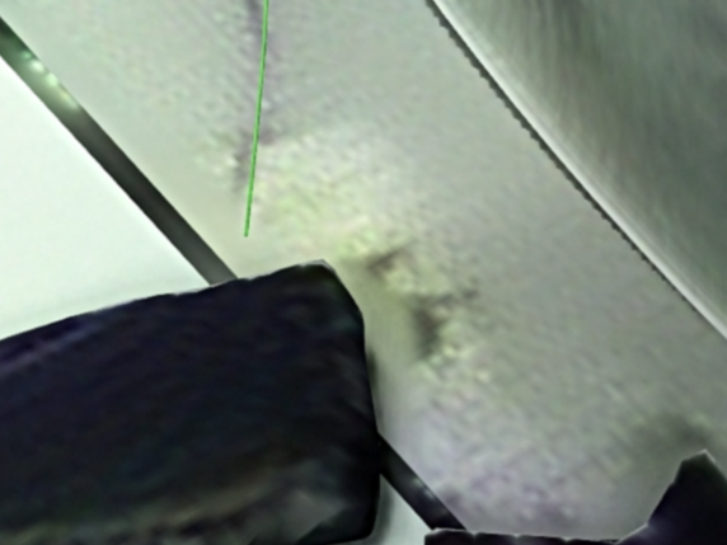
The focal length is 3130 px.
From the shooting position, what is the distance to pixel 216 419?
289mm

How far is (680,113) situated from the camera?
0.969 feet

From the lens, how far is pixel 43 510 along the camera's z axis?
0.284 m

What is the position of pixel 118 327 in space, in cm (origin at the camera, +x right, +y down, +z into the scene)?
(-2.3, 0.5, 29.7)

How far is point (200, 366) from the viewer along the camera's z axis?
0.293 meters

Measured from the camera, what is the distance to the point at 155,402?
29.1cm

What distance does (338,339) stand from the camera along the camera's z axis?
11.55 inches

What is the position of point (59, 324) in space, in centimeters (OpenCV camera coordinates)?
(-2.9, 0.5, 30.0)

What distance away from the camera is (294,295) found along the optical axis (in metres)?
0.296

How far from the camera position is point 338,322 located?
295mm
